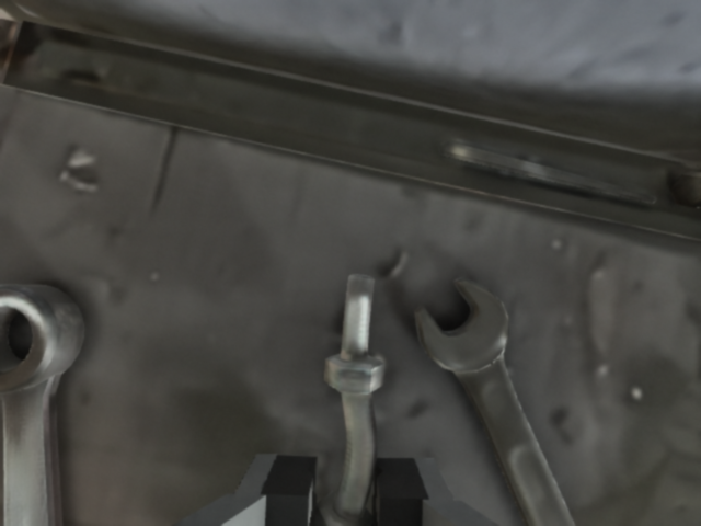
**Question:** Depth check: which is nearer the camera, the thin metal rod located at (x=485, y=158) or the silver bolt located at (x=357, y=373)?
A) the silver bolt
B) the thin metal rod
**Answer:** A

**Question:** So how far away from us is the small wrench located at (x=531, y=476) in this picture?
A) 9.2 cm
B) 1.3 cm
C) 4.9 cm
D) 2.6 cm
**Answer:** A

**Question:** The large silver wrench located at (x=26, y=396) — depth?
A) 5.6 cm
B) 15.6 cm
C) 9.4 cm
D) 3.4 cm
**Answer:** C

